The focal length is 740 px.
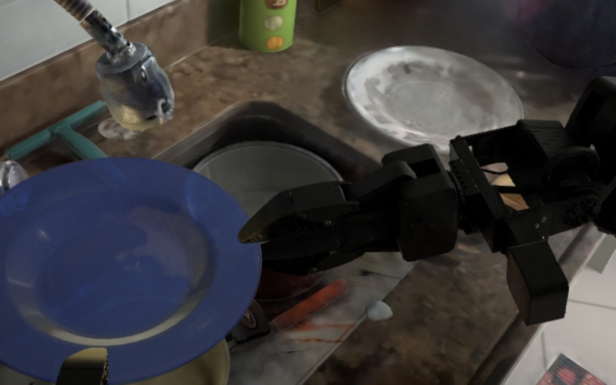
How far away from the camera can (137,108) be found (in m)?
0.552

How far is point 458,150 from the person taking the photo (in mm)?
618

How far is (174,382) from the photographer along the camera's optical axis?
777mm

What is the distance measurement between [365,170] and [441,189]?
334 mm

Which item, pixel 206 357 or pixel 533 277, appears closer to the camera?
pixel 533 277

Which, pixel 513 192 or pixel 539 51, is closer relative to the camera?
pixel 513 192

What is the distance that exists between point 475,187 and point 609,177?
0.108 metres

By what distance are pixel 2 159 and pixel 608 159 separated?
0.585 meters

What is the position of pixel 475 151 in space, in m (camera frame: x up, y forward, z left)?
(0.035, 0.639, -0.145)

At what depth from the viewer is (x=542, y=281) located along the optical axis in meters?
0.515

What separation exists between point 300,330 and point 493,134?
0.342 metres

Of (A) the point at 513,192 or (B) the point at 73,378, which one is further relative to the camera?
(A) the point at 513,192

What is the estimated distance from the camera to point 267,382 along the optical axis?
0.793m

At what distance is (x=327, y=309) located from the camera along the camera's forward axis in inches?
34.33

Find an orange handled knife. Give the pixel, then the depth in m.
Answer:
[338,287], 0.881 m

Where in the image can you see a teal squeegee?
[74,120]

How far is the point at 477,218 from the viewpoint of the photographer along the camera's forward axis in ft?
1.970

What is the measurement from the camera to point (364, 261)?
0.933 meters

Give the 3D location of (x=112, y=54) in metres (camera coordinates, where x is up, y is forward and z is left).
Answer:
(0.101, 0.542, 0.144)
